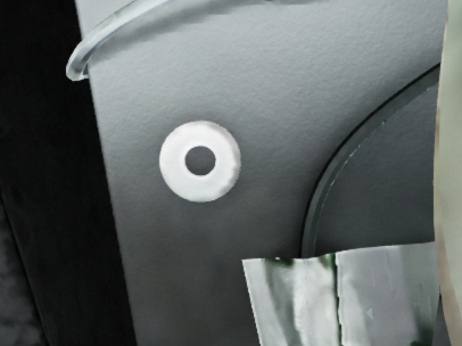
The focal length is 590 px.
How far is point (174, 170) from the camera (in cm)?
16.2
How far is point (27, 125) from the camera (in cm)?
22.6
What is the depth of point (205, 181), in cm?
16.2
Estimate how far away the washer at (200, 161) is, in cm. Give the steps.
True size ≈ 2.2 cm
Edge pixels: (200, 120), (200, 201)
Size in the image = 201 - 120 = 81 px
Distance = focal length × true size / size in the image = 590 × 2.2 / 81 = 16.0 cm
